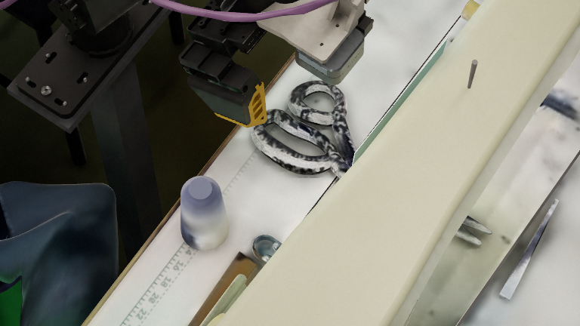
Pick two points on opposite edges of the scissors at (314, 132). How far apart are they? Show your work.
Real span ≈ 9.9 cm
Endpoints: (281, 167), (346, 99)
Apparent span = √((346 − 281)² + (167 − 99)²) = 94 px
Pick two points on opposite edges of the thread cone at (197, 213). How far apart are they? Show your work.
Real span ≈ 4.5 cm
Endpoints: (180, 213), (226, 213)
Apparent span = 226 − 180 = 46 px
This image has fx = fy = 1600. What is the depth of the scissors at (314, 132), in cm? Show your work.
Distance from the camera = focal length × real span ÷ apparent span = 1600 × 9.9 ÷ 94 = 168.5 cm
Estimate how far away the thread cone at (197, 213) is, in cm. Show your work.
Distance from the camera = focal length × real span ÷ apparent span = 1600 × 4.5 ÷ 46 = 156.5 cm
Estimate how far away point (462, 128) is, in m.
1.332
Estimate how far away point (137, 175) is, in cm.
192.9
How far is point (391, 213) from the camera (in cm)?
130.0
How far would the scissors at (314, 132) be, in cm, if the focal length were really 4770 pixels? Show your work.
Distance from the camera = focal length × real span ÷ apparent span = 4770 × 9.9 ÷ 94 = 502.4 cm
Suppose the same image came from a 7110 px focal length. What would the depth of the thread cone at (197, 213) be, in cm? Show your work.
Distance from the camera = focal length × real span ÷ apparent span = 7110 × 4.5 ÷ 46 = 695.5 cm
